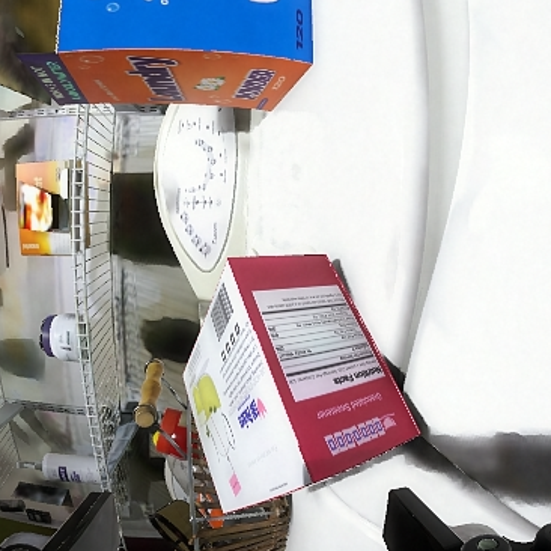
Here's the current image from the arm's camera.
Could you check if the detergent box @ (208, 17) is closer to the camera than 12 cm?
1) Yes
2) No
2
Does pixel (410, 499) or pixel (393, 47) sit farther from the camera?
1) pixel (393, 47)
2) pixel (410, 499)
1
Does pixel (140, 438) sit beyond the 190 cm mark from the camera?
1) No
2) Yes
1
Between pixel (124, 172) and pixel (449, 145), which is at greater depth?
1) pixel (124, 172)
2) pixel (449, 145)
1
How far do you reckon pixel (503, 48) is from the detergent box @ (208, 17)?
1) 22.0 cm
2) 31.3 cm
1
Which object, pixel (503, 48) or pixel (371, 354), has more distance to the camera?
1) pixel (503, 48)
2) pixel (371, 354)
2
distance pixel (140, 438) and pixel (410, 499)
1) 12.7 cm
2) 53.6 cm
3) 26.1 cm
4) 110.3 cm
4
